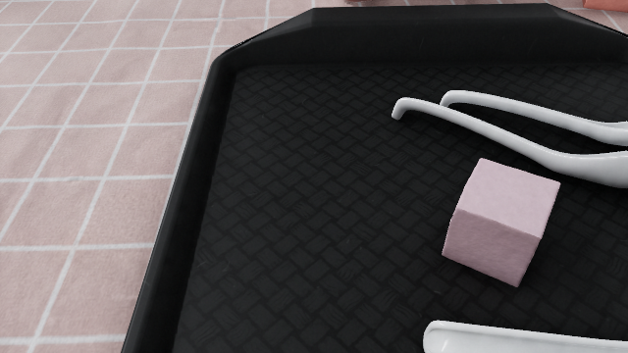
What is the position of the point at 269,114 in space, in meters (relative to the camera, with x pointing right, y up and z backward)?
(-0.027, 0.038, -0.296)

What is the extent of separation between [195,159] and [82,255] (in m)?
0.071

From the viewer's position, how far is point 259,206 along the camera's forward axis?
0.790 ft

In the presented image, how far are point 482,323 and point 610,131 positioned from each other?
0.453ft

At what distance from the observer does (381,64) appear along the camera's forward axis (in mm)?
334

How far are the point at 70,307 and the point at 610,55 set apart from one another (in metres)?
0.359

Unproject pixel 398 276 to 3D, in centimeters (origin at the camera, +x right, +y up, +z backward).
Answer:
(3.7, -4.3, -20.9)

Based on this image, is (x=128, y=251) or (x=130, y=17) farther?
(x=130, y=17)

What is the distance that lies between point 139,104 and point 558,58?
0.931 ft

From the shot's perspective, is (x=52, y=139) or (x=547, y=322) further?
(x=52, y=139)

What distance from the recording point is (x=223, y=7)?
0.416m

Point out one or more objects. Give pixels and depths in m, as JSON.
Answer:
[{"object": "white spoon", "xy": [609, 164], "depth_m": 0.224}, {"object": "pink cube", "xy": [506, 223], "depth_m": 0.186}]

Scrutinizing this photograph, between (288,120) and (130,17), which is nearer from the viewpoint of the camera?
(288,120)

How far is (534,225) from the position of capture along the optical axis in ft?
0.606

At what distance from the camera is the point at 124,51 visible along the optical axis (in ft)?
1.198

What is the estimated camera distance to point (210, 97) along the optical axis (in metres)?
0.292

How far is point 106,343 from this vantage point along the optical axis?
0.637ft

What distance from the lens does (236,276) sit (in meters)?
0.211
